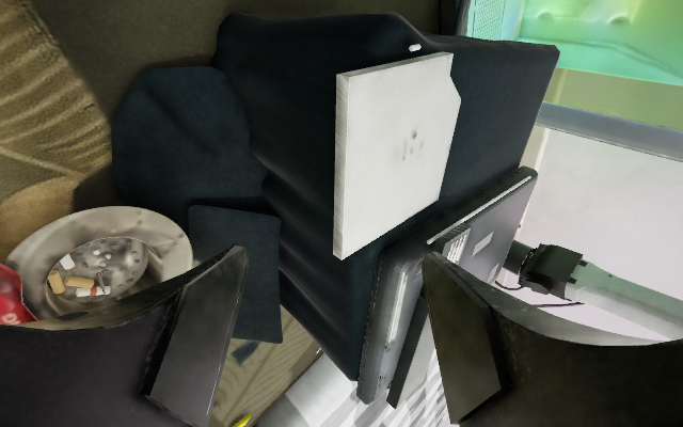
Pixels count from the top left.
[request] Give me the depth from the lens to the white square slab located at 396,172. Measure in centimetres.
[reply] 24 centimetres
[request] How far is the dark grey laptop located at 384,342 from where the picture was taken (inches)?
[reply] 13 inches
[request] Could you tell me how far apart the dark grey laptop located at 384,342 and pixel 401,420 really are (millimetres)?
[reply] 1054 millimetres
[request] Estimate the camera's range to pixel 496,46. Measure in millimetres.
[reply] 300 millimetres
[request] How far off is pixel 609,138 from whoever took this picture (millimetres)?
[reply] 476 millimetres
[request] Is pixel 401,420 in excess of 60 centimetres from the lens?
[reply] yep
